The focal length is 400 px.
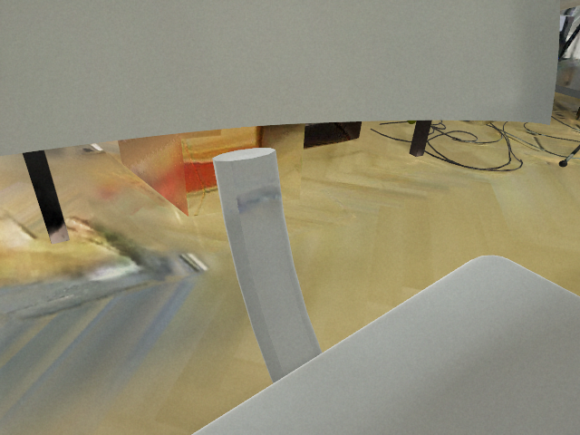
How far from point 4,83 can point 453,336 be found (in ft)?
0.865

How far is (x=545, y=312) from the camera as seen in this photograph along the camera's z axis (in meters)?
0.273

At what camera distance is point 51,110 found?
0.165 m

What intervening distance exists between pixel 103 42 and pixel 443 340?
0.243 m

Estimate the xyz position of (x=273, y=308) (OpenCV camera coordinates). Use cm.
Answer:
(-1.1, 5.8, 25.8)

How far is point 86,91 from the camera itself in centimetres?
17.3

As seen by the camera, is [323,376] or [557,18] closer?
[323,376]

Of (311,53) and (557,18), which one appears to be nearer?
(311,53)

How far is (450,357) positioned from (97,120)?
0.227 metres

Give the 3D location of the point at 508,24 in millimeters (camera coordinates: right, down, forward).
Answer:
(153, -135, 281)

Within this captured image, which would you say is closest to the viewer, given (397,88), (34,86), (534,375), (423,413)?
(34,86)

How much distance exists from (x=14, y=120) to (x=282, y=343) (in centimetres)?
18.7

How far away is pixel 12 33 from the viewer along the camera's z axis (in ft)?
0.502

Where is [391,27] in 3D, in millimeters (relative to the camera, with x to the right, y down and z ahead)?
(64, -119, 253)

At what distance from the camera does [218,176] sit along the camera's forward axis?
0.243 metres

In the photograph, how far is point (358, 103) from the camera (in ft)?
0.837

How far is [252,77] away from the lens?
0.717ft

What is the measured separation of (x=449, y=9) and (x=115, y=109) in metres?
0.221

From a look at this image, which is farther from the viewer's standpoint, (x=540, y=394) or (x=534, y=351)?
(x=534, y=351)

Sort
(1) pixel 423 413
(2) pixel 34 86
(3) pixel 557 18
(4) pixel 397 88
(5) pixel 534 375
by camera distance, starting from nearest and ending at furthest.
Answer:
(2) pixel 34 86 < (1) pixel 423 413 < (5) pixel 534 375 < (4) pixel 397 88 < (3) pixel 557 18

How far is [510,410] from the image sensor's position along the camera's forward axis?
21.0 cm

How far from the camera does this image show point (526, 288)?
11.55 inches

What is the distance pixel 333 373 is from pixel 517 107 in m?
0.235
